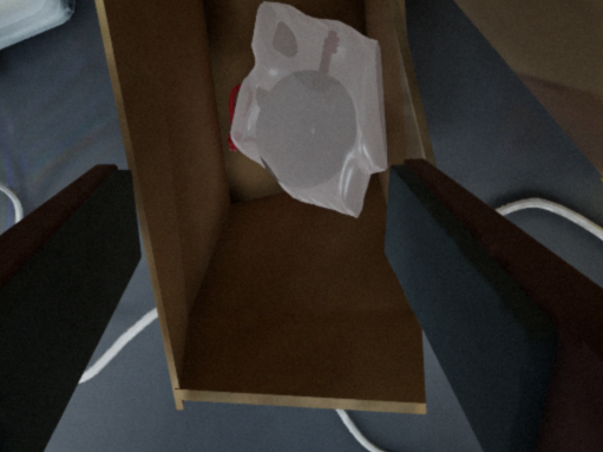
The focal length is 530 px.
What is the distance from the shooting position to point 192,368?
0.525ft

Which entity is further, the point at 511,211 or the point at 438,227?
the point at 511,211

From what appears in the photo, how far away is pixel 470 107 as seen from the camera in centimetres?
25.9

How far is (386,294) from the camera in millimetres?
188

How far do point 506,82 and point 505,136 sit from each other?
0.084 ft

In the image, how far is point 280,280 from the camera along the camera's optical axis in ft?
0.674

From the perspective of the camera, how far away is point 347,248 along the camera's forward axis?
21.7cm

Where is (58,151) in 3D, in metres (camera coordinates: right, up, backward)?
(-0.140, 0.043, -0.296)

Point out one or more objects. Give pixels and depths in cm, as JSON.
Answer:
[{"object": "translucent bag", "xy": [310, 130], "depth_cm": 23.0}]

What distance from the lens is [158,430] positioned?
33.2cm

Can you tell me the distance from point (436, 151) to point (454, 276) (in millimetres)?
206

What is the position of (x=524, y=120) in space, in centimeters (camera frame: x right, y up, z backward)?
(10.6, 5.0, -25.7)

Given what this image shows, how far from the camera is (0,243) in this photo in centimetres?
6.6

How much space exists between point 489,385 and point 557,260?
0.66 inches

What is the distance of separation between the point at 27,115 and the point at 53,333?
0.273 meters

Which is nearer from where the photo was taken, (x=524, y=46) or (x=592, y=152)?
(x=524, y=46)

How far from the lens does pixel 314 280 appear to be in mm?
202

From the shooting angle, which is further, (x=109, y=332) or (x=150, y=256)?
(x=109, y=332)
